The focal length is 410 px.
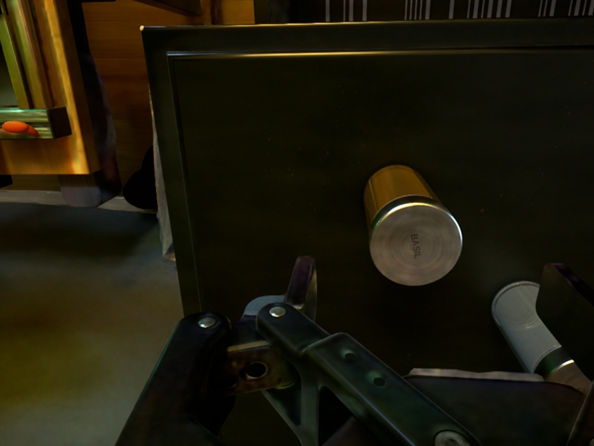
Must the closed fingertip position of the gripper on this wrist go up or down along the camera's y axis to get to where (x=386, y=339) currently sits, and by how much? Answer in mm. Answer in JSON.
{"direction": "down", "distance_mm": 75}

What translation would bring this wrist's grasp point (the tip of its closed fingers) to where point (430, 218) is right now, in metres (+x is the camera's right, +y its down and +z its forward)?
(0.012, -0.020, 0.026)

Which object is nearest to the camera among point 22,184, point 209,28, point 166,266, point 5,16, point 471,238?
point 209,28

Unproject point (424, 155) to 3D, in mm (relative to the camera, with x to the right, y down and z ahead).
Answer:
(85, -46, 270)

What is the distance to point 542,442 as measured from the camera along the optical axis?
0.241ft

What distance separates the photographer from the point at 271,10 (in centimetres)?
30.3

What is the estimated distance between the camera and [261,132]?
277mm

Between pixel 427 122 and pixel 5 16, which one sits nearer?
pixel 427 122

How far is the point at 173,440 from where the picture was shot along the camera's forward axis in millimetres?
74

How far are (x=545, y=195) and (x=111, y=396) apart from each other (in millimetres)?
652

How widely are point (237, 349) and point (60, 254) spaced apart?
1239 millimetres

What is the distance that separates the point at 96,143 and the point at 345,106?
0.542m

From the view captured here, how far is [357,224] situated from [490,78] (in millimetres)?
127

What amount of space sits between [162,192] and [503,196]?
88.3 cm

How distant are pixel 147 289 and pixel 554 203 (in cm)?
91.3

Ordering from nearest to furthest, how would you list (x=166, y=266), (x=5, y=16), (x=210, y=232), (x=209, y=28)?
(x=209, y=28), (x=210, y=232), (x=5, y=16), (x=166, y=266)

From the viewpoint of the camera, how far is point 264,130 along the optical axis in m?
0.277

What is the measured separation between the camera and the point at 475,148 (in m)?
0.265

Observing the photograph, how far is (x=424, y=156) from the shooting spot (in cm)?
27.1

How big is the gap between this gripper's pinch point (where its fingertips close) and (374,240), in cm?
3.7

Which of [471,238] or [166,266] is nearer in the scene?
[471,238]

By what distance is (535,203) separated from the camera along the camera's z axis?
0.896ft

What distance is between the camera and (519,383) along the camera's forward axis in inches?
3.46

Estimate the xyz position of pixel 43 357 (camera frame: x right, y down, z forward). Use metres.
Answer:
(-0.448, 0.237, 0.750)

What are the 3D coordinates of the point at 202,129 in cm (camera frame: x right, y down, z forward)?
(-6.4, -6.3, 28.1)

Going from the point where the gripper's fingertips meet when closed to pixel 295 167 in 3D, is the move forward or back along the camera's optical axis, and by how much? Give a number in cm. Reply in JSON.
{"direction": "forward", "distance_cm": 11.8}

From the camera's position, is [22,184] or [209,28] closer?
[209,28]
